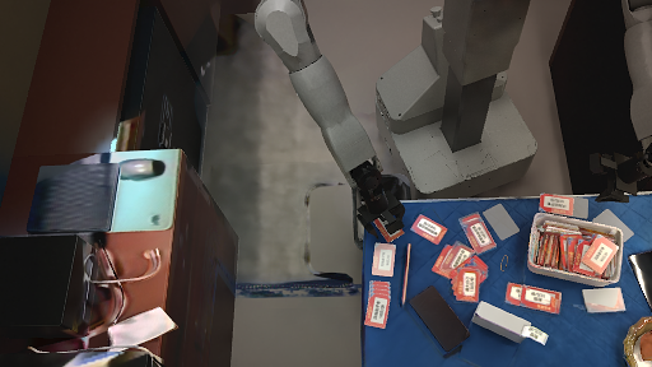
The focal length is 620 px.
Estimate the distance that separates the white plastic bin at (576, 222) and the white label printer at (502, 319). 1.1 feet
Estimate the distance that separates pixel (637, 120) and pixel (588, 274). 1.3 feet
Estimate the distance that separates pixel (489, 167) and pixel (462, 269). 2.6 feet
